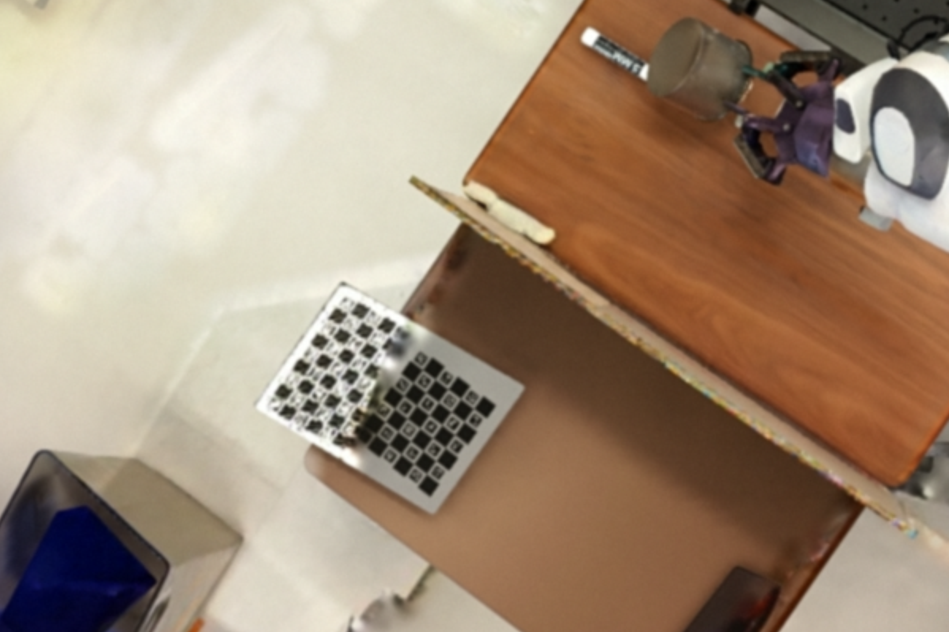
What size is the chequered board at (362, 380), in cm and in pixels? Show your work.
Physical size ≈ 27.0 cm
Opposite edges: (297, 341), (479, 451)
Apparent size = √((479 - 297)² + (451 - 341)²) = 213 px
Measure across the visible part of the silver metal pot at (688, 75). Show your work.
Physical size ≈ 8.8 cm
Opposite edges: (682, 109), (720, 32)
Apparent size = √((720 - 682)² + (109 - 32)²) = 86 px
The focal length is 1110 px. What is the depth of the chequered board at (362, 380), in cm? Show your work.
Depth = focal length × physical size / apparent size = 1110 × 27.0 / 213 = 140.7 cm
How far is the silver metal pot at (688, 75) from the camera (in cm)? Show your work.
Depth = focal length × physical size / apparent size = 1110 × 8.8 / 86 = 113.6 cm
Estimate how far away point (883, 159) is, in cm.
89.9
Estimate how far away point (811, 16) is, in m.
1.265
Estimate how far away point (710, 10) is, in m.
1.262
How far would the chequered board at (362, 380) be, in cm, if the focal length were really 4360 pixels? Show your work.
Depth = focal length × physical size / apparent size = 4360 × 27.0 / 213 = 552.7 cm
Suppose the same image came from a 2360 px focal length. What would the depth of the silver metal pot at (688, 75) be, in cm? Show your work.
Depth = focal length × physical size / apparent size = 2360 × 8.8 / 86 = 241.5 cm
